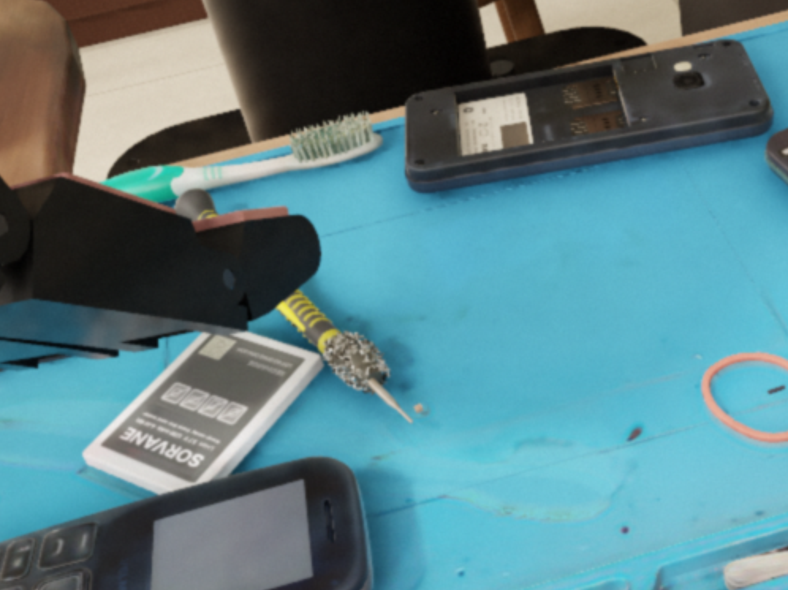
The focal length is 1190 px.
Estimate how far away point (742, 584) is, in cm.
25.5
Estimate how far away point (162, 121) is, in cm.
202.8
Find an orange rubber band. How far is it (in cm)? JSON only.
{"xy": [706, 394], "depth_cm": 30.3}
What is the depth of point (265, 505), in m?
0.279
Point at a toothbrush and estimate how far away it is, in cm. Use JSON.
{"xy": [340, 135], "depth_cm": 41.5}
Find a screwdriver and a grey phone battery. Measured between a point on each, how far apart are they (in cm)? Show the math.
Screwdriver: pixel (356, 361), depth ≈ 32.2 cm
Grey phone battery: pixel (173, 435), depth ≈ 31.6 cm
Difference across the image ≈ 5.2 cm
Depth difference = 32.2 - 31.6 = 0.6 cm
Total distance = sqrt(difference across the image^2 + depth difference^2) = sqrt(5.2^2 + 0.6^2) = 5.2 cm
